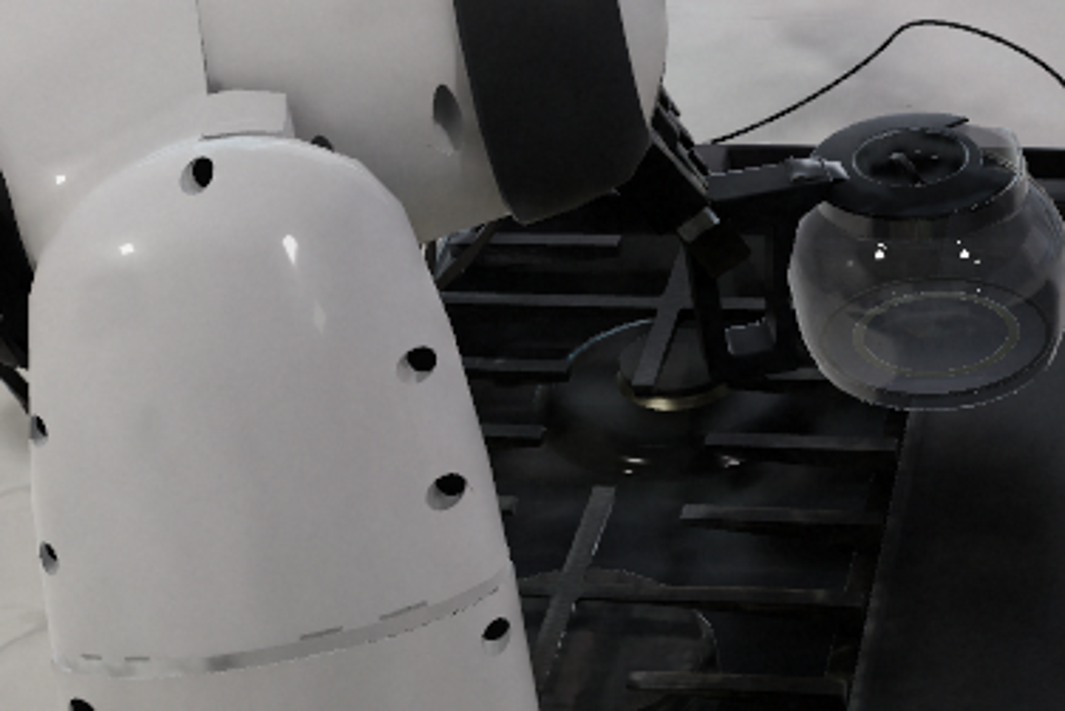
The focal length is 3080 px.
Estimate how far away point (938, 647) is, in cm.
123.9
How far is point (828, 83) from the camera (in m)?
1.787
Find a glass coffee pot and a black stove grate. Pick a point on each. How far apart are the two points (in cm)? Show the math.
Glass coffee pot: at (967, 290), depth: about 130.8 cm
Black stove grate: at (831, 692), depth: about 121.6 cm
Offset across the image: about 16.5 cm
Depth offset = 130.8 - 121.6 = 9.2 cm
Distance = sqrt(offset across the image^2 + depth offset^2) = sqrt(16.5^2 + 9.2^2) = 18.9 cm
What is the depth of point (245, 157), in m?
0.702
